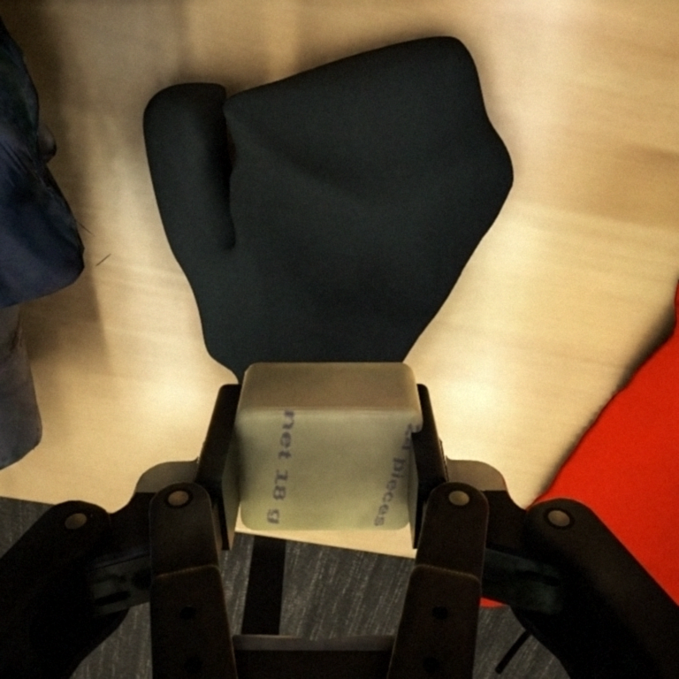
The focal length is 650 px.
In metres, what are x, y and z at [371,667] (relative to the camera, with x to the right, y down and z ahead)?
(0.005, 0.051, 0.101)

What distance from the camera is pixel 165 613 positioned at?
10.2 centimetres

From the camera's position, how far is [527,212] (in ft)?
0.75

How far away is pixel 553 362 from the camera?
0.847 ft

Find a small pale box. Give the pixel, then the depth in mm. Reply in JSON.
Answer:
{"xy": [330, 457], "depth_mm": 153}

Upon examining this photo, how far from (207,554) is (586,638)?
7.5 centimetres

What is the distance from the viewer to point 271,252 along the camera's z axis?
0.19m

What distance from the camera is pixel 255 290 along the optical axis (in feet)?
0.69

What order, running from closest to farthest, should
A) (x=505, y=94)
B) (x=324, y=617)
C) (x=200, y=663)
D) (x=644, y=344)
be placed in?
(x=200, y=663)
(x=505, y=94)
(x=644, y=344)
(x=324, y=617)

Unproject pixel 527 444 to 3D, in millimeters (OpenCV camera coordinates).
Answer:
(81, 45, 279)

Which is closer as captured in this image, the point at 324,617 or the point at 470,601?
the point at 470,601

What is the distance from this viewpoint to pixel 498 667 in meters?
0.37

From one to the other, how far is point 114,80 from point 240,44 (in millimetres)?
42

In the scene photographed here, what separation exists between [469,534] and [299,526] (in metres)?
0.06

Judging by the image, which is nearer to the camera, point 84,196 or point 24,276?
point 24,276

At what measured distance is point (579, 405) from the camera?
26.9 centimetres

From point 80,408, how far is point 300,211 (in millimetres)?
155

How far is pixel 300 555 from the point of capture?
1.75 metres
